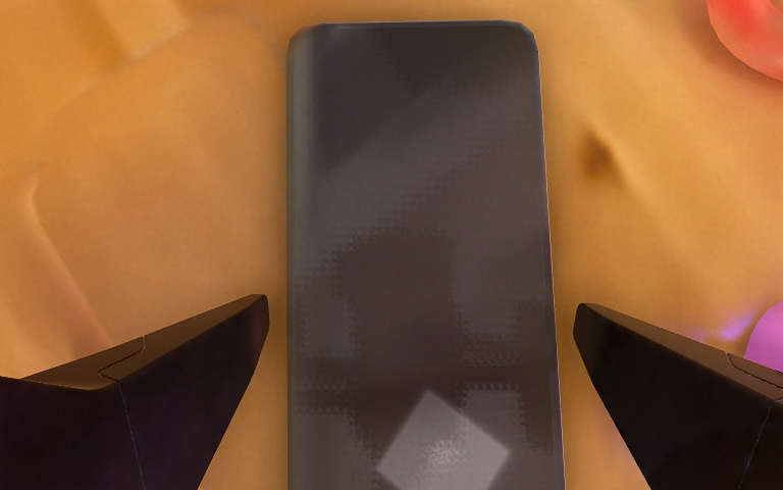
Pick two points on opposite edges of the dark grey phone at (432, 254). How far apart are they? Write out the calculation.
Physical size ≈ 7.4 cm
Opposite edges: (286, 256), (551, 254)
Size in pixels = sqrt((551 - 286)^2 + (256 - 254)^2) = 265 px
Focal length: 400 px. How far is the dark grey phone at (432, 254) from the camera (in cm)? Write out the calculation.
Distance = focal length * physical size / size in pixels = 400 * 7.4 / 265 = 11.2 cm
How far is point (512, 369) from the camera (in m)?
0.108
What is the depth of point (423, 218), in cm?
11.2
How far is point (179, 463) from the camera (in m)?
0.073
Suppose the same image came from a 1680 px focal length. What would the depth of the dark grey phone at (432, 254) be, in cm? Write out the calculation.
Distance = focal length * physical size / size in pixels = 1680 * 7.4 / 265 = 46.9 cm
